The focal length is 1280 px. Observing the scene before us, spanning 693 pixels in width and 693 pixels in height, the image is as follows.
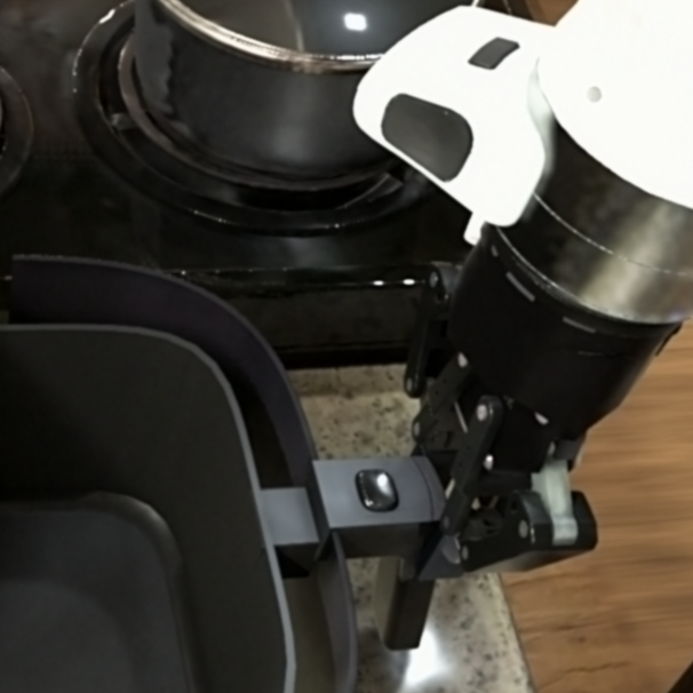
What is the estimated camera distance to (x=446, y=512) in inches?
19.50

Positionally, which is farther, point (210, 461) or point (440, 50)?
point (210, 461)

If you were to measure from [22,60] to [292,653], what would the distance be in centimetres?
45.4

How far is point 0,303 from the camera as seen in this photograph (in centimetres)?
64.1

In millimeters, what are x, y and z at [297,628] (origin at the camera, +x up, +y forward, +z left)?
(-124, 554, 21)

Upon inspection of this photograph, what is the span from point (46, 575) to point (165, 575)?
0.056m

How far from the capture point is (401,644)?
0.591 metres

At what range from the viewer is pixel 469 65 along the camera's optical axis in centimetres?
40.2

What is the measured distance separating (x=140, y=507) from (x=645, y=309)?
321 millimetres

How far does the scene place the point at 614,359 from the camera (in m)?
0.412

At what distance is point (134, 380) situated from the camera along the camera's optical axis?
1.871ft

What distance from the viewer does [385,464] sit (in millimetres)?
518

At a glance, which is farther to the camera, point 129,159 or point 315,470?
point 129,159

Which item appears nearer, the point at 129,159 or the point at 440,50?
the point at 440,50

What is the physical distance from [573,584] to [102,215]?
1.146 m

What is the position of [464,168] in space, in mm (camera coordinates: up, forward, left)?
(53, 395, -36)

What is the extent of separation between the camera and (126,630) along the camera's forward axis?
1.924 ft
